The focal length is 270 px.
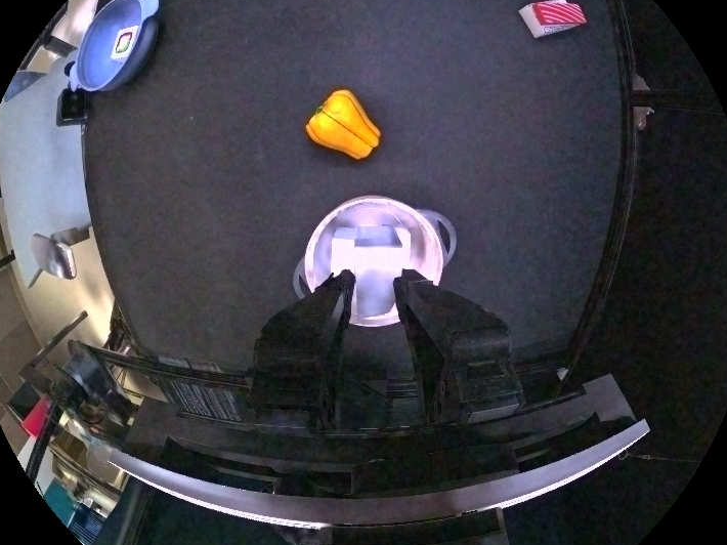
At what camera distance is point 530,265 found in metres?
0.295

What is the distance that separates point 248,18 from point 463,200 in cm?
29.6

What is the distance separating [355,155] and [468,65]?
0.499 feet

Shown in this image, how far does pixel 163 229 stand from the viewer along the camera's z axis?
261mm

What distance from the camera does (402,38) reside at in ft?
0.618

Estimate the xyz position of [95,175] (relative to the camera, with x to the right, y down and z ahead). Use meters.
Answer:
(-0.361, -0.127, 0.221)

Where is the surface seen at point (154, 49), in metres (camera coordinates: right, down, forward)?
(-0.238, -0.251, 0.166)

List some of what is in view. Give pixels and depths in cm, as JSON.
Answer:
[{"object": "yellow toy bell pepper", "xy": [342, 140], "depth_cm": 19.9}, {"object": "white rectangular block", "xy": [376, 246], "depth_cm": 12.1}]

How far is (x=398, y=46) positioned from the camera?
0.192m

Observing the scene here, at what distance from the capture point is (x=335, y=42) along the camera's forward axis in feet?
0.621

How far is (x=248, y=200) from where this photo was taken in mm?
254

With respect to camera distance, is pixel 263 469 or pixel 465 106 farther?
pixel 465 106

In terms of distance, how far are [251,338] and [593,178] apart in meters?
0.494

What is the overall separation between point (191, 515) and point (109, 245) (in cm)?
46.6

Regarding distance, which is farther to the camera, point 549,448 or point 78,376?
point 78,376

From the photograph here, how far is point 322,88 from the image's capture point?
0.689 ft

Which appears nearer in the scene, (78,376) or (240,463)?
(240,463)

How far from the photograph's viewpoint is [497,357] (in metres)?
0.069
